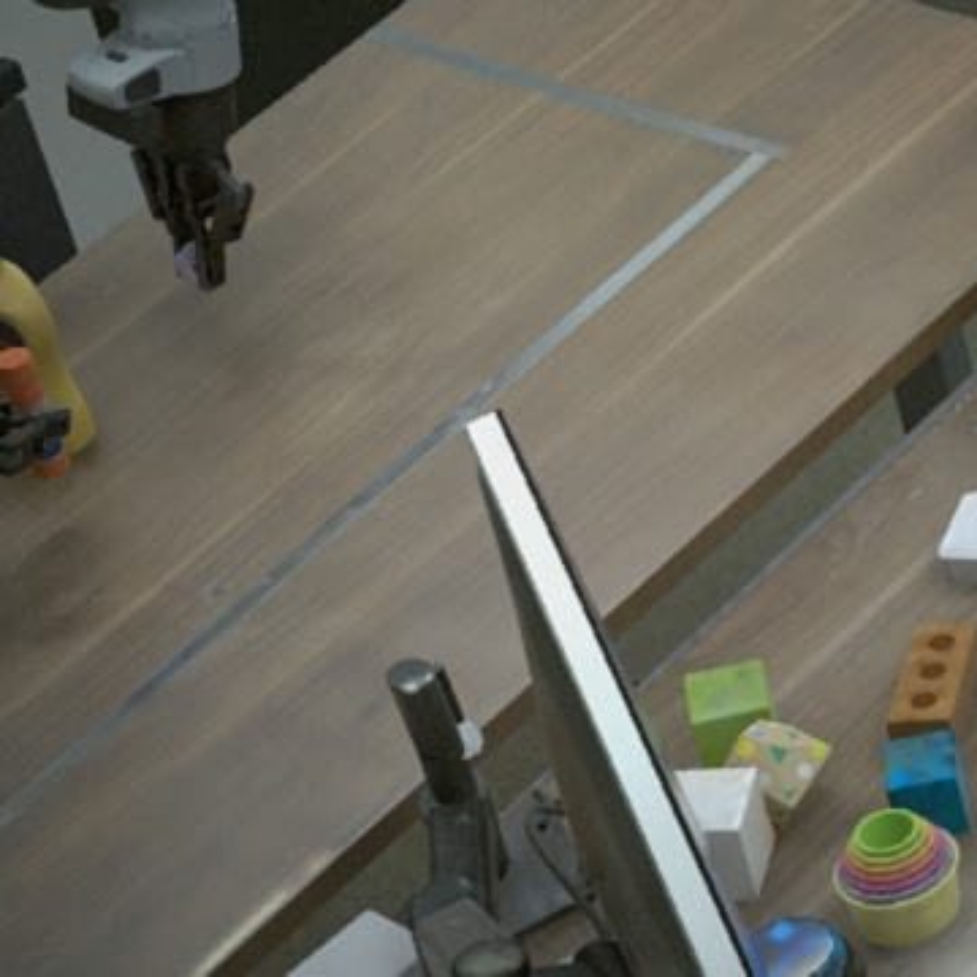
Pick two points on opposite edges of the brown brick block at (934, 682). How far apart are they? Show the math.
Real size ≈ 5.2 cm
Opposite edges: (901, 673), (973, 694)
Size in pixels = √((973 − 901)² + (694 − 673)²) = 75 px
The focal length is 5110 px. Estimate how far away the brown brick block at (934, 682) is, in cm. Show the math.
Depth = focal length × real size / size in pixels = 5110 × 5.2 / 75 = 354.3 cm
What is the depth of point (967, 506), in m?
3.668
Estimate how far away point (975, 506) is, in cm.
366.6
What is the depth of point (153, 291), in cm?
407.0
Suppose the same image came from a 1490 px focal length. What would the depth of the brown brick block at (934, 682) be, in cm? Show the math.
Depth = focal length × real size / size in pixels = 1490 × 5.2 / 75 = 103.3 cm
